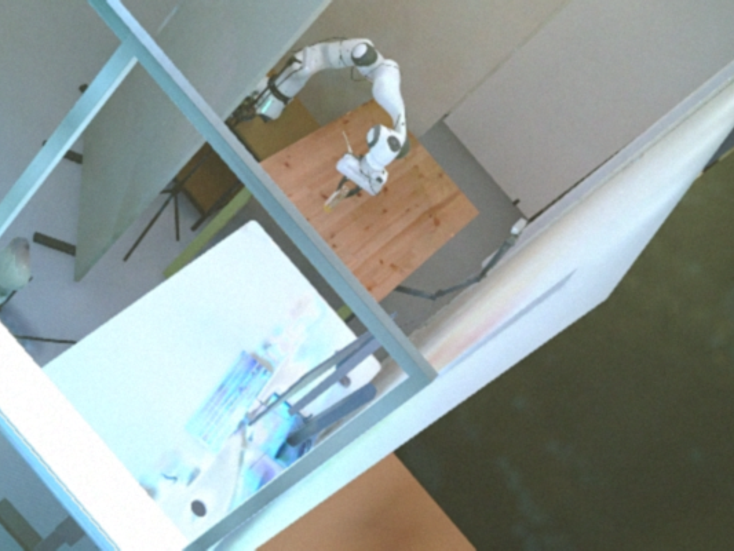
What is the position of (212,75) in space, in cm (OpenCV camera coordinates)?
(-56.0, -72.8, 432.6)

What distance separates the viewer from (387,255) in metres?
5.003

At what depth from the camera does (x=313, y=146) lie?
200.58 inches

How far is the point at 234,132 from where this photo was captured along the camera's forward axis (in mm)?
5125

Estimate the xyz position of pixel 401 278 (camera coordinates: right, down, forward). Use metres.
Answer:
(0.144, 0.014, 4.974)

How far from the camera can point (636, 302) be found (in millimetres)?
4615

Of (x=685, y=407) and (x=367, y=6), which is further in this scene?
(x=367, y=6)

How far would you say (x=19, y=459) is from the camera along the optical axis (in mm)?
4245

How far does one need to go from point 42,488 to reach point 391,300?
2345 millimetres

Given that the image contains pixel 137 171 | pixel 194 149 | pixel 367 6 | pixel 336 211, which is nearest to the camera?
pixel 194 149

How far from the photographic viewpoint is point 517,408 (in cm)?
506.7

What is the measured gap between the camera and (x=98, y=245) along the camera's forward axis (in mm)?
4710

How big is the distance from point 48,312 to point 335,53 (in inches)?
62.16

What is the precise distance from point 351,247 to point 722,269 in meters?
1.469

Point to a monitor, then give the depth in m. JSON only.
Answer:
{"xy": [266, 437], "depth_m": 3.977}

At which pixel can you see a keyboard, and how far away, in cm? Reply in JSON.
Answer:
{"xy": [215, 412], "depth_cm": 388.8}

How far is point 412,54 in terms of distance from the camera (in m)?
5.523

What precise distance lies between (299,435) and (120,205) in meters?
1.283

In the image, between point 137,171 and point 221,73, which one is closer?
point 221,73
